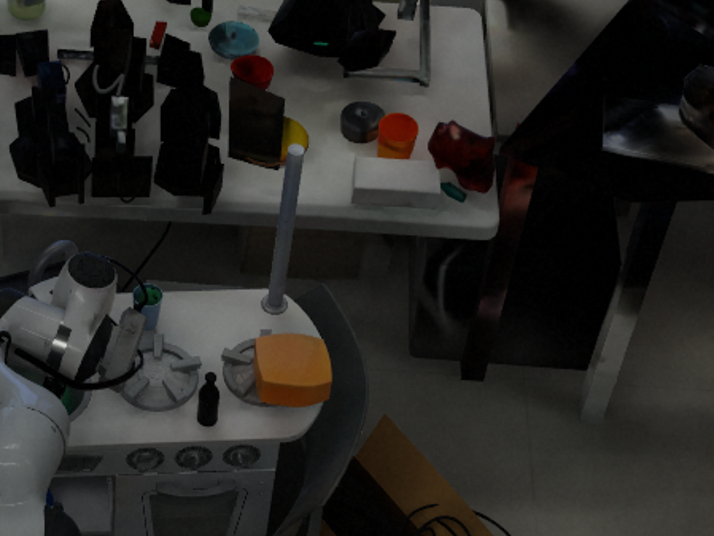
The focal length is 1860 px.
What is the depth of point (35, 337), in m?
2.556
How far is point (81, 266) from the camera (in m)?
2.586
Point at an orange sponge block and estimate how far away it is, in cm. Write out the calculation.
Position in the image: (283, 377)
Edge pixels: (254, 369), (330, 369)
Size in the image = 330 - 254 = 76 px
Actual size ≈ 11.7 cm
Distance from the camera = focal length * actual size / size in the image = 1860 * 11.7 / 76 = 286.3 cm
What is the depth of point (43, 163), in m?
3.442
